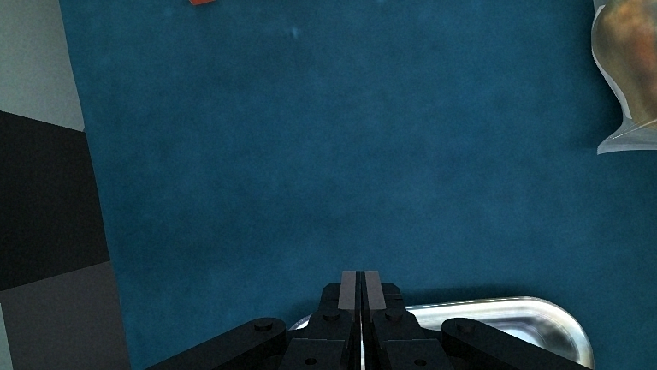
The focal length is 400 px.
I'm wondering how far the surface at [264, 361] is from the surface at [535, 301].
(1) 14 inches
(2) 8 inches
2
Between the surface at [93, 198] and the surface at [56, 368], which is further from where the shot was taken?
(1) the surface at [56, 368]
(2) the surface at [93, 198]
1
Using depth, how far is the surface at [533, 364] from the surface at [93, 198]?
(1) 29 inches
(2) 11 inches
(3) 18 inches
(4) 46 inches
3
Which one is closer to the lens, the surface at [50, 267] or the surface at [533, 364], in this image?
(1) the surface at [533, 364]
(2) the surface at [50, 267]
1
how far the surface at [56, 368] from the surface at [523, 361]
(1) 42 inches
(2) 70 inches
1
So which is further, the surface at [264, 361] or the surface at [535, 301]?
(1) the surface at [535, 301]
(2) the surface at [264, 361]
1
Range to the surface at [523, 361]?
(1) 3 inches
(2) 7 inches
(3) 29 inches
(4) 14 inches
1
